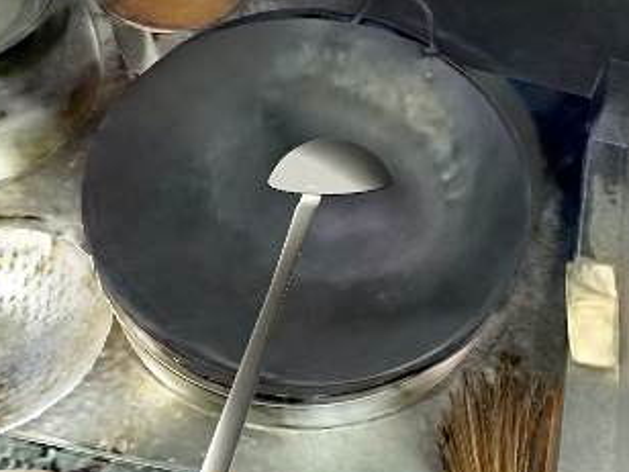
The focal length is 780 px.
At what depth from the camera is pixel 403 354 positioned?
747 millimetres

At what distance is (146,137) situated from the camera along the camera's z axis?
0.876m

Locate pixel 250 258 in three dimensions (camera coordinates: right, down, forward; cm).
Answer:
(-6.3, 2.3, 88.6)

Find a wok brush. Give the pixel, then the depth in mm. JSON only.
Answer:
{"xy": [489, 458], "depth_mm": 743}

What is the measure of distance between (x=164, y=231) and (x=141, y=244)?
0.113ft

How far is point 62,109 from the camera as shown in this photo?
100.2 cm

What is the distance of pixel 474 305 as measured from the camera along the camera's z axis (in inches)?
30.20

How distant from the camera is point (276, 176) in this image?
85.5cm

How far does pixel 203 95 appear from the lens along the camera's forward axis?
91.6 centimetres

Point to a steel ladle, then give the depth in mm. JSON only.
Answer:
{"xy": [337, 172], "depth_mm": 821}

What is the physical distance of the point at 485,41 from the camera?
41.83 inches

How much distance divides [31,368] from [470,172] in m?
0.499

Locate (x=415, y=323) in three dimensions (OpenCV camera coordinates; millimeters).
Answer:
(106, 89, 795)

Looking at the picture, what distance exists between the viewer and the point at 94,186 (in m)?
0.814
